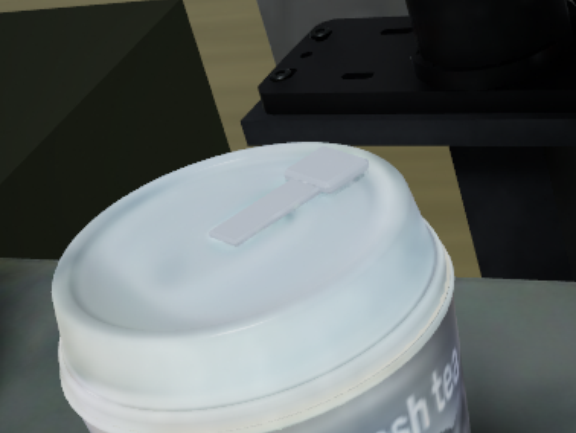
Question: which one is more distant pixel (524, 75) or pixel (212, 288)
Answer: That would be pixel (524, 75).

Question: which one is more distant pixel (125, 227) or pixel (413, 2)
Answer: That would be pixel (413, 2).

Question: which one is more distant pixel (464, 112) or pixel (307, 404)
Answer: That would be pixel (464, 112).

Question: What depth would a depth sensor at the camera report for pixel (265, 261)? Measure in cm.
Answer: I'd estimate 38.3 cm.

